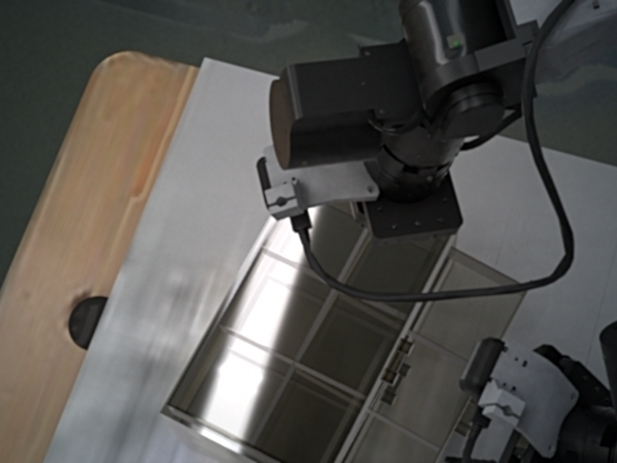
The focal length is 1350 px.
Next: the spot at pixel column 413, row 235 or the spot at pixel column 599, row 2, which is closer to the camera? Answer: The spot at pixel column 599, row 2.
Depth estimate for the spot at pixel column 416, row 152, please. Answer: 84.8 cm.
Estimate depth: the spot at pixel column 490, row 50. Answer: 74.8 cm.
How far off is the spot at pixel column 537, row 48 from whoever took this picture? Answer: 73.8 cm.
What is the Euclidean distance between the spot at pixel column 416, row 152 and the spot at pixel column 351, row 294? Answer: 10.7 cm.
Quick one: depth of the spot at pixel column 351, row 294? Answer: 88.7 cm.
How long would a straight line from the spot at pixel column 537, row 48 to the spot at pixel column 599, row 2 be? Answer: 4.4 cm.
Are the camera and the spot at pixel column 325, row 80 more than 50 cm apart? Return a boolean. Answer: True
